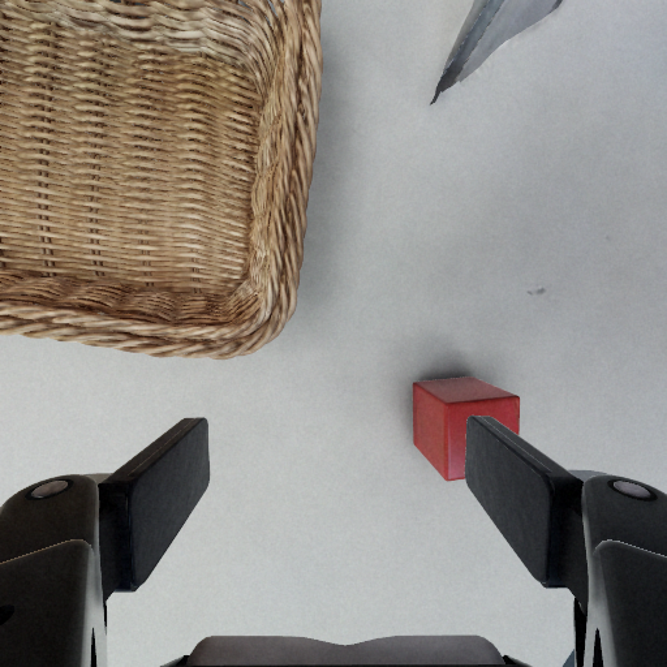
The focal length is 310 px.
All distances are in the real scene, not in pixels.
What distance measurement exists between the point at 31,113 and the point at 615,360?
424mm

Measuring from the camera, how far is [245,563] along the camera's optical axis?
0.752 feet

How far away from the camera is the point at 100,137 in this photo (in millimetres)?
171

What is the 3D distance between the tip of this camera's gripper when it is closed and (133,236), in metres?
0.160

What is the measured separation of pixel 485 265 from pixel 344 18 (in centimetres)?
18.4

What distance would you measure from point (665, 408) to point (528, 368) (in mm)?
142

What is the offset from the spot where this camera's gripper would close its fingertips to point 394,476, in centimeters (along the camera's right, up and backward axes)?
(4.5, -7.5, -13.5)

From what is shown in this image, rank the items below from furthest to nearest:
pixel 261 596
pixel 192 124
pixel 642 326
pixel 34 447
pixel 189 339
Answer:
pixel 642 326 → pixel 261 596 → pixel 34 447 → pixel 192 124 → pixel 189 339

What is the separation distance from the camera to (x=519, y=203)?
0.230 m

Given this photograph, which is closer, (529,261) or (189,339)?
(189,339)

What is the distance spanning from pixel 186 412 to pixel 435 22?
302 millimetres

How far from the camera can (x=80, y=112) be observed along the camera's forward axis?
0.552ft

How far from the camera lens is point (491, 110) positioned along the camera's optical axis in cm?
21.7

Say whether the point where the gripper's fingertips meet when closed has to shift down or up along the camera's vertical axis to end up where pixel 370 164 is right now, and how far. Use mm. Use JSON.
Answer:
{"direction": "up", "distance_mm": 147}

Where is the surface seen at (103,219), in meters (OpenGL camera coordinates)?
(-0.127, 0.063, -0.174)

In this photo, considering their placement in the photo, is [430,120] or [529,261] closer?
[430,120]

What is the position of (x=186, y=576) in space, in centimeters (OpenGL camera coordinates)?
(-10.4, -17.3, -22.4)

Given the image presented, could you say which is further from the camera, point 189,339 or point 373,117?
point 373,117

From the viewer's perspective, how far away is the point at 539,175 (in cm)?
22.9

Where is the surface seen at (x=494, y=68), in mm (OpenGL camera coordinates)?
(108, 179, -212)

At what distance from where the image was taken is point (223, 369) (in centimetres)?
21.1

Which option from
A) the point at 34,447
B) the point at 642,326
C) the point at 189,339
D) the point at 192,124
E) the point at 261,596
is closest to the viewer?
the point at 189,339

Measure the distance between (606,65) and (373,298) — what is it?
0.737 feet

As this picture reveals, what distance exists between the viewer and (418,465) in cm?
24.2

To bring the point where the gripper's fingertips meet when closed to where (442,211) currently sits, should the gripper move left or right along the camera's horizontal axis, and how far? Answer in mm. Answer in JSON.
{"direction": "right", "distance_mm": 76}

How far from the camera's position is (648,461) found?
0.276 metres

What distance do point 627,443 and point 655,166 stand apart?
0.225m
